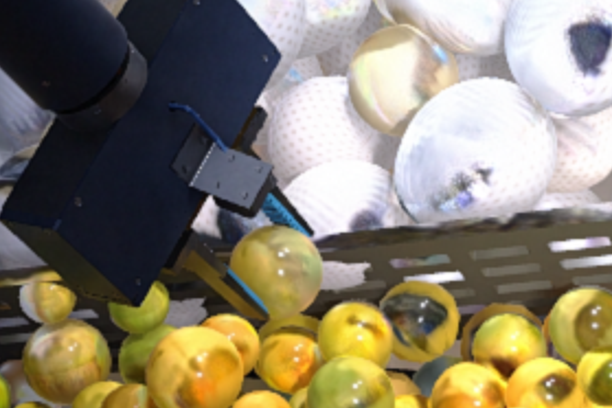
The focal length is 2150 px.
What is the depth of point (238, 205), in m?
1.088
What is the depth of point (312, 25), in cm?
142.3
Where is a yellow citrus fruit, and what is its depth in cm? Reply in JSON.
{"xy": [279, 251], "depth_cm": 117.1}
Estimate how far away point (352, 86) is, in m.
1.393
